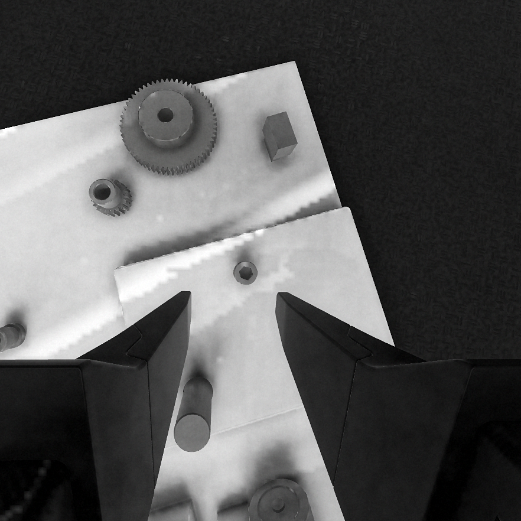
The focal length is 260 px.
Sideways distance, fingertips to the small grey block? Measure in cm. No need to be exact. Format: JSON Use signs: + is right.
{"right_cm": 3}

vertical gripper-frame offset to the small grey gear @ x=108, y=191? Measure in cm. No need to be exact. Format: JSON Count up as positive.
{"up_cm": 4}

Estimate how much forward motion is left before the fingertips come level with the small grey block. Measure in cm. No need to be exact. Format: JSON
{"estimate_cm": 7}

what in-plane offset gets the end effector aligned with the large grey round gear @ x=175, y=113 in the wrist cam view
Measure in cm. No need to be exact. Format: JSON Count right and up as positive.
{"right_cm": -3, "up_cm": 9}

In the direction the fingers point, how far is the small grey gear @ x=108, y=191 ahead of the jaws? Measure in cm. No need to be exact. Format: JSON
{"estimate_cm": 8}

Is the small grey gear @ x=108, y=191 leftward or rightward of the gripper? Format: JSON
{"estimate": "left"}

